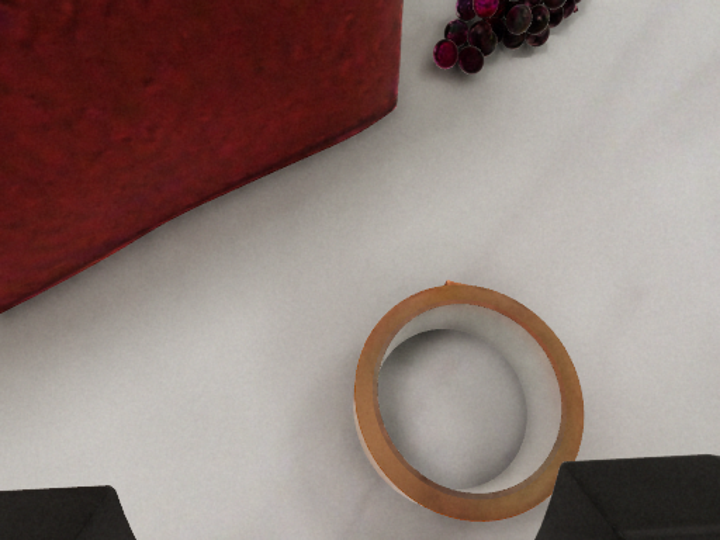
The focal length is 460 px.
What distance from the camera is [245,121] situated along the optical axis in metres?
0.228

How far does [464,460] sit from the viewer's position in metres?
0.215

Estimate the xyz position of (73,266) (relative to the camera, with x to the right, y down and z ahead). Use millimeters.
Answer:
(-150, -2, 240)

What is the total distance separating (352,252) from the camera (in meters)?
0.256

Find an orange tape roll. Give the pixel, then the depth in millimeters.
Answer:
(549,425), 195 millimeters

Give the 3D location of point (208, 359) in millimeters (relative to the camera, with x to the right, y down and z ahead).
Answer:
(-76, 45, 230)

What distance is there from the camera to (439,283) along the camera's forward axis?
0.250 m

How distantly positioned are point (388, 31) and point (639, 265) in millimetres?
188

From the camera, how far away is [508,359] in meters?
0.232

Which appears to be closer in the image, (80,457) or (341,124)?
(80,457)

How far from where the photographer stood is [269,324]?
0.238m

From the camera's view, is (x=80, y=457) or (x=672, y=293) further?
(x=672, y=293)

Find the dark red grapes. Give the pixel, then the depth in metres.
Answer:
(483, 44), 0.305 metres

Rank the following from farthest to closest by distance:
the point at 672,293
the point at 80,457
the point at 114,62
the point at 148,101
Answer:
1. the point at 672,293
2. the point at 80,457
3. the point at 148,101
4. the point at 114,62

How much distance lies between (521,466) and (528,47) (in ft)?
0.913

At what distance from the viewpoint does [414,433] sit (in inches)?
8.61

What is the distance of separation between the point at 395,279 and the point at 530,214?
9.1cm

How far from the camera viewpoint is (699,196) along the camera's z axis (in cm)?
27.8

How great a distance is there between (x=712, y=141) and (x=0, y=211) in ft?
1.292
